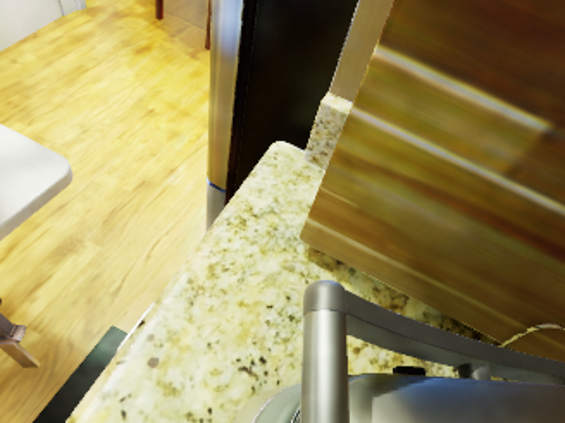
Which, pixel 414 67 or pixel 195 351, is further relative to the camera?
pixel 195 351

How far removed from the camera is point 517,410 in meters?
0.218

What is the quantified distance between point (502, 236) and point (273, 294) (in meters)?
0.220

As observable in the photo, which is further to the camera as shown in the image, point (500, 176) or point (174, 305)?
point (174, 305)

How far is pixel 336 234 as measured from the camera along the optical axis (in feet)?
1.195

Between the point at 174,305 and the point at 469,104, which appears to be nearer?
the point at 469,104

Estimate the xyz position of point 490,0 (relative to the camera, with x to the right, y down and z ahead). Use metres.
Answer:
(0.102, -0.103, 0.167)

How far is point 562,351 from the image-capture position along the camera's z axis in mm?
337

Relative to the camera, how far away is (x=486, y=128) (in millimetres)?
214

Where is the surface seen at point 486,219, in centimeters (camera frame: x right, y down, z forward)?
(15.4, 0.5, 26.5)

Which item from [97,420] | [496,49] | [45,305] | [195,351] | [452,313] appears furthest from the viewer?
[45,305]

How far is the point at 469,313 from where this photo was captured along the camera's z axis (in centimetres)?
36.0

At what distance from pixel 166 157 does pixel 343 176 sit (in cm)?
140.9

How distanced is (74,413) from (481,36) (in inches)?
14.97

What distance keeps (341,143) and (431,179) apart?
0.071 metres

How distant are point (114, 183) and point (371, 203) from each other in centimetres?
137.3

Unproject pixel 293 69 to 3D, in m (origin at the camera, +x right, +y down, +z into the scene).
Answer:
(0.016, -0.175, 0.449)

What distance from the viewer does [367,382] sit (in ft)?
0.742

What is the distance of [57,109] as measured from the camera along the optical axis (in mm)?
1642

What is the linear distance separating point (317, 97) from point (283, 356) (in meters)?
0.302

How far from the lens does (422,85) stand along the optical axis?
0.214 meters

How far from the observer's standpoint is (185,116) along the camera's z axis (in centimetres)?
174.4

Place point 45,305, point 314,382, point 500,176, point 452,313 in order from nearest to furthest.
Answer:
1. point 314,382
2. point 500,176
3. point 452,313
4. point 45,305
